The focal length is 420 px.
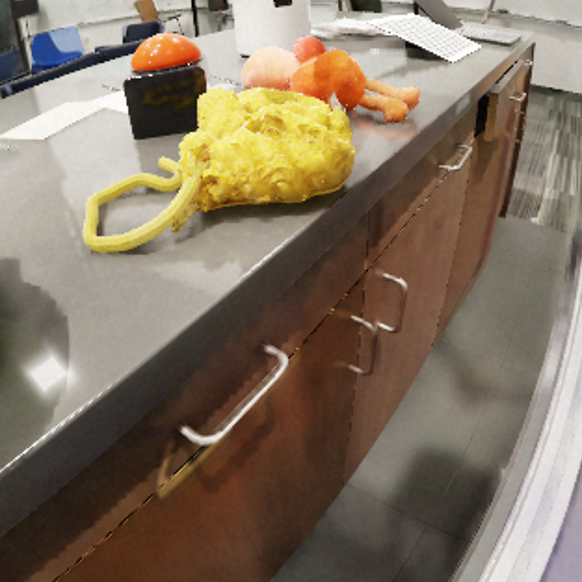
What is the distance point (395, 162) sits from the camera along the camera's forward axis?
39.7 centimetres

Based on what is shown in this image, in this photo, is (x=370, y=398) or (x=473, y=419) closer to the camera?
(x=370, y=398)

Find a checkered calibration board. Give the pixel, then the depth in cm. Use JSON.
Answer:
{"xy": [443, 43], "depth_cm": 79.4}

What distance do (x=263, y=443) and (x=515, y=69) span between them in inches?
41.39

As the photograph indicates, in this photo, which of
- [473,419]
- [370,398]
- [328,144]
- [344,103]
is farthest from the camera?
[473,419]

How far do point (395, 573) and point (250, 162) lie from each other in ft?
3.243

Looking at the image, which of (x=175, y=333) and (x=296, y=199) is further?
(x=296, y=199)

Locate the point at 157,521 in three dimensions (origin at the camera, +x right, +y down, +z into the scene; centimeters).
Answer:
(-11.3, 20.4, 32.2)

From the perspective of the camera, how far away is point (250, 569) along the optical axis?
0.619m

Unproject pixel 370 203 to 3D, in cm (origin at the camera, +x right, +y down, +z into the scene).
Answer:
(7.4, -7.9, 38.0)

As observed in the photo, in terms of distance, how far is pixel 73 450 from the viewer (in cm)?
19.0

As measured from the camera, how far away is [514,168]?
1726 mm

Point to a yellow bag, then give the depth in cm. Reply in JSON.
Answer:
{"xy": [289, 149], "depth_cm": 29.3}

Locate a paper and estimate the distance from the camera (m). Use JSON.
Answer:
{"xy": [41, 127], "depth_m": 0.540}

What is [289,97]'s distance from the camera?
37.7cm

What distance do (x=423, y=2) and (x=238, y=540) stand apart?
137.9 centimetres

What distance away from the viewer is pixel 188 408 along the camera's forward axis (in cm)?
29.9

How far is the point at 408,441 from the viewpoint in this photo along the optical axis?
3.666 ft

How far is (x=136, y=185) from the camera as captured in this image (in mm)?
348

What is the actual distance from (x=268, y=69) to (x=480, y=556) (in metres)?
0.538
